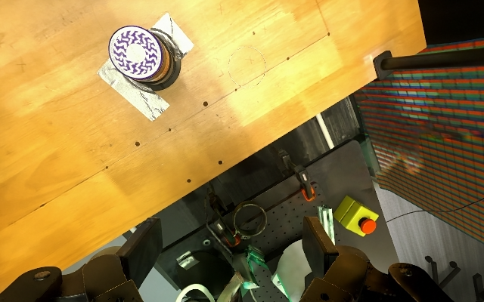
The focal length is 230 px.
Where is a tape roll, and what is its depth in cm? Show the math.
Location: (262, 226)
Edge pixels: (249, 200), (249, 236)
Size in the image = 236 - 200 = 36 px
Physical size: about 8.7 cm
Depth = focal length * physical size / size in the image = 230 * 8.7 / 36 = 55.6 cm
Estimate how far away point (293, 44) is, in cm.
47.9
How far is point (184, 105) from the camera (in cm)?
46.5
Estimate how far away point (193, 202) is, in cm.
147.4
